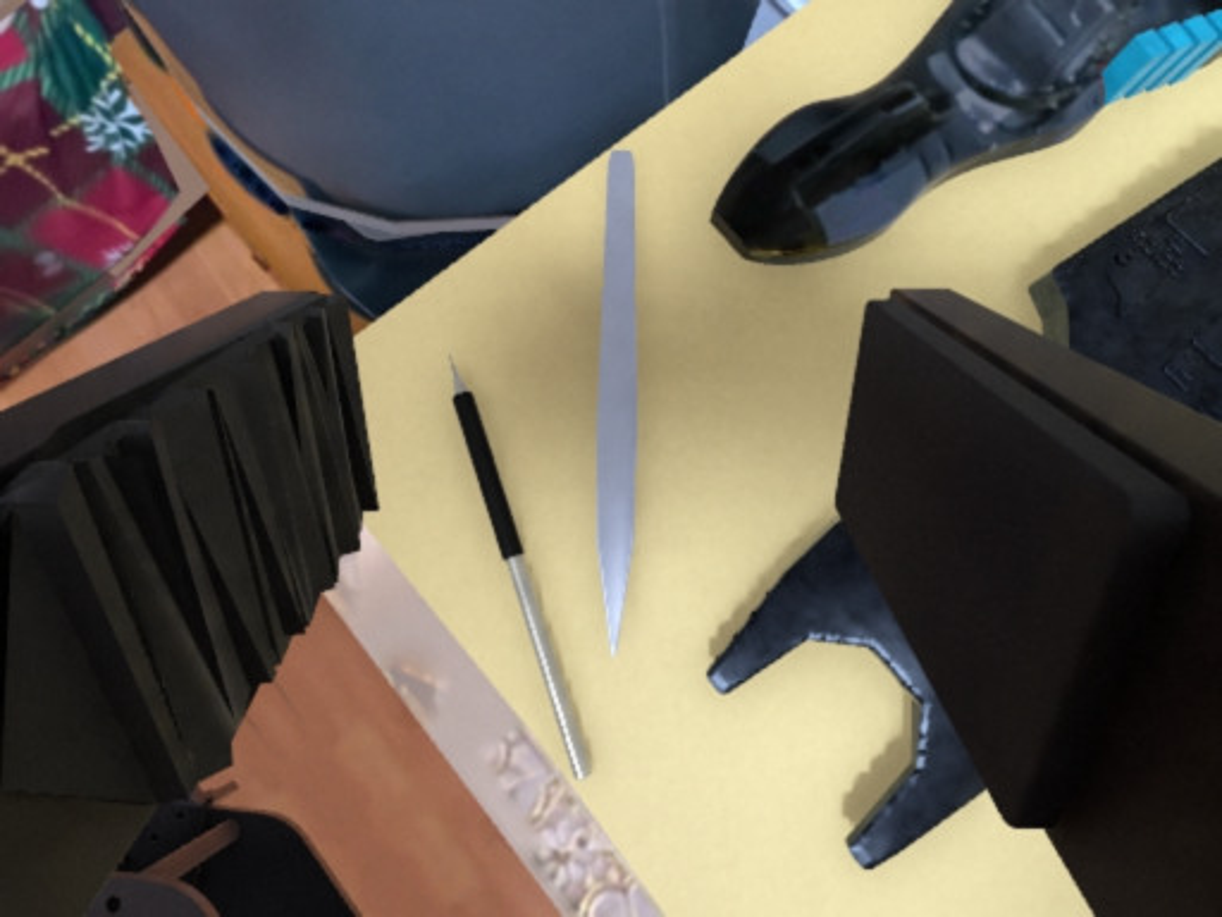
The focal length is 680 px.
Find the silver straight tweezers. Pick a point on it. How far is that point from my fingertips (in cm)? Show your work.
Where the fingertips would meet: at (603, 409), depth ≈ 8.3 cm
Silver straight tweezers: at (619, 192), depth ≈ 21.3 cm
Forward = object depth - fingertip depth = 21.3 - 8.3 = 13.0 cm
Right of the fingertips ≈ 0.3 cm
Down from the fingertips ≈ -7.7 cm
Distance = √(forward² + right² + down²) = √(13.0² + 0.3² + (-7.7)²) = 15.1 cm
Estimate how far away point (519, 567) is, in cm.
19.0
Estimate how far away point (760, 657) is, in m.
0.176
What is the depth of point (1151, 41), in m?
0.184
